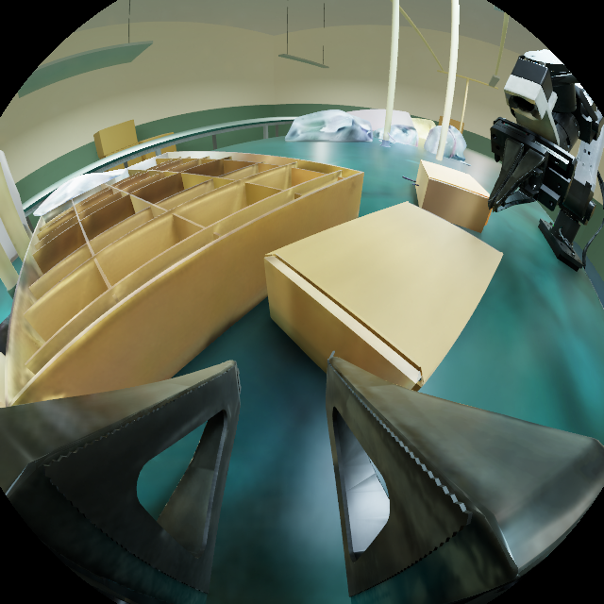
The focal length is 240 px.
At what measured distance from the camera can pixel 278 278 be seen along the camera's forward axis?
0.448 ft

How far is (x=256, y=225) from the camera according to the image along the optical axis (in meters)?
0.145

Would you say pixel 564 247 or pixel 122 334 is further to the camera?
pixel 564 247

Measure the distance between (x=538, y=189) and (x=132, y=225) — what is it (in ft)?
1.359

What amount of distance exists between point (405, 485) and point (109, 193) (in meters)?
0.488

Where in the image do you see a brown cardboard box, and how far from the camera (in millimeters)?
(404, 326), 102 millimeters

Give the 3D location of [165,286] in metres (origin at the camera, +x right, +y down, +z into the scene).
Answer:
(-0.069, -0.008, 0.110)

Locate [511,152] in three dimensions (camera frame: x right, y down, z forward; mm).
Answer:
(197, -140, 136)

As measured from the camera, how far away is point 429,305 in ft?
0.366

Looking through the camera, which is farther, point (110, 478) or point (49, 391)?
point (49, 391)

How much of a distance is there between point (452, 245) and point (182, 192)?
26.8 cm

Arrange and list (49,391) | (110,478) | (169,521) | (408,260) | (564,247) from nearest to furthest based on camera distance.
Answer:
1. (110,478)
2. (169,521)
3. (49,391)
4. (408,260)
5. (564,247)

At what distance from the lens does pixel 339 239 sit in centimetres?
15.3

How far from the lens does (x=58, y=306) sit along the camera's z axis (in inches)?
4.50

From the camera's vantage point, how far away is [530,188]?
152 millimetres

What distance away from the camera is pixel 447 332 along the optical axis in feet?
0.325

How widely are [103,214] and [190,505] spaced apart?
0.323 m

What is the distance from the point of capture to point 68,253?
0.639 feet
